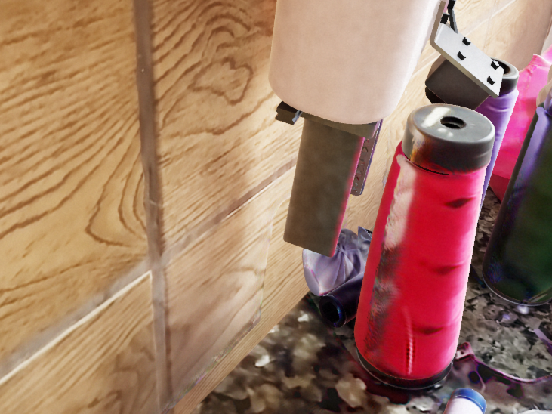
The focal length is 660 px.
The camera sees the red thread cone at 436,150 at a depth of 23.9 cm.
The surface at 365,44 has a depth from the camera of 20.6 cm.
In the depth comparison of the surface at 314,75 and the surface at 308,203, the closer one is the surface at 314,75.
